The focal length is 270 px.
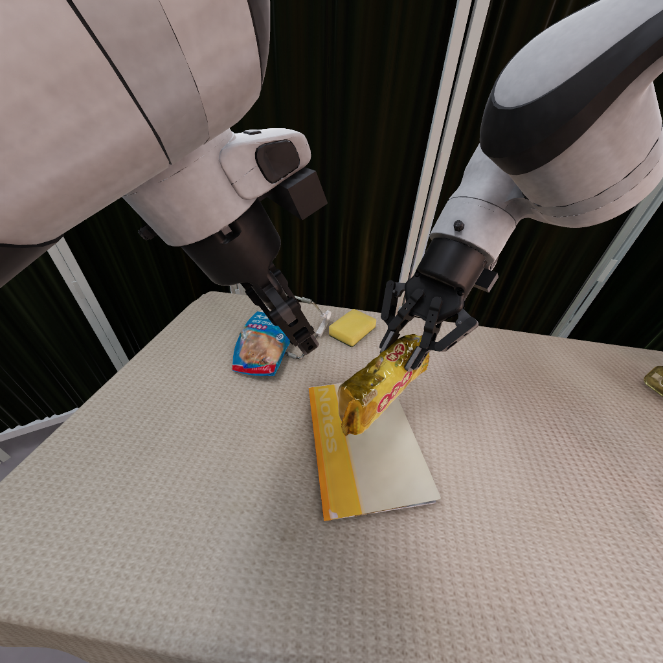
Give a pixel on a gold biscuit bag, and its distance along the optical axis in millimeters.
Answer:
[353,405], 322 millimeters

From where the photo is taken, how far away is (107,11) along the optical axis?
65mm

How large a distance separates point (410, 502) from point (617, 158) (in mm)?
392

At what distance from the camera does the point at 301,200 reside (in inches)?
7.95

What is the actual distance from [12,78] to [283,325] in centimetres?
18.3

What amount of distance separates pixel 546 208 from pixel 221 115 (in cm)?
30.8

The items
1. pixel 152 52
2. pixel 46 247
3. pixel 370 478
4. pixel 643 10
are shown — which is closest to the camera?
pixel 152 52

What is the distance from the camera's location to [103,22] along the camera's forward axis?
0.214 ft

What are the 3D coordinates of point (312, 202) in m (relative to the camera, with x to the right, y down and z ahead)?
(-0.015, -0.099, 0.207)

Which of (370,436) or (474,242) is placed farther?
(370,436)

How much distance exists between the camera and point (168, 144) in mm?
97

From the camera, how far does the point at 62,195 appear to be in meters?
0.09

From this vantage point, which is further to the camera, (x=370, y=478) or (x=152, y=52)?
(x=370, y=478)

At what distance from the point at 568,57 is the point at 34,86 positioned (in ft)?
0.91

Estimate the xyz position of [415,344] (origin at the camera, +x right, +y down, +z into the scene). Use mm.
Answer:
(124, 19, 395)

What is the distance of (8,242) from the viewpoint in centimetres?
8.6

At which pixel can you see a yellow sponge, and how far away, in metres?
(357, 324), 0.626 metres

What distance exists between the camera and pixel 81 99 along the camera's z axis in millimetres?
71

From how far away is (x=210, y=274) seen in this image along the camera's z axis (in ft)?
0.74
